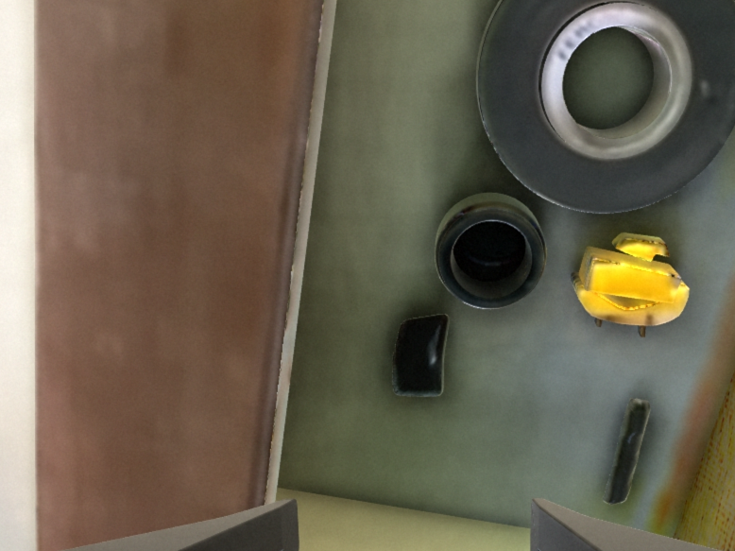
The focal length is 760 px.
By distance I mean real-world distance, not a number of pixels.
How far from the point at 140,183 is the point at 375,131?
7.9 centimetres

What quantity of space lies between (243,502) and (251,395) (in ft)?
0.113

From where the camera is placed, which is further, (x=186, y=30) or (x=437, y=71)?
(x=437, y=71)

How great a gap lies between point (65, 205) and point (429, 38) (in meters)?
0.113

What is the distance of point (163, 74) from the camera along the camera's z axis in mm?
184

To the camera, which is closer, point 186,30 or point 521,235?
point 186,30

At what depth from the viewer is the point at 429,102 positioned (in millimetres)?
237

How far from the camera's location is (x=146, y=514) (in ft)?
0.733

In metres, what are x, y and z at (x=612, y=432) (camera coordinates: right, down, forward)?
(0.089, 0.057, 0.266)

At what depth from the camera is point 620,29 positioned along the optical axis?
0.224 meters

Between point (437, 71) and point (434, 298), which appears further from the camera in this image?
point (434, 298)

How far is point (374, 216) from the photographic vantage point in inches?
9.87

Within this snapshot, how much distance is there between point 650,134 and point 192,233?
13.0cm

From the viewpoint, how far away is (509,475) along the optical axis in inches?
10.86

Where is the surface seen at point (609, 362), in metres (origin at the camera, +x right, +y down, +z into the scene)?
(0.085, 0.030, 0.258)

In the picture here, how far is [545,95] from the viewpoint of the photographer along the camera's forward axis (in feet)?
0.702

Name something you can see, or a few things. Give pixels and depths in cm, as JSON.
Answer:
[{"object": "curved black rectangular cap", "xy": [416, 357], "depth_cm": 25.6}, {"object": "black tape roll", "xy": [651, 162], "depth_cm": 21.7}]

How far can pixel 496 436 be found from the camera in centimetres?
27.1
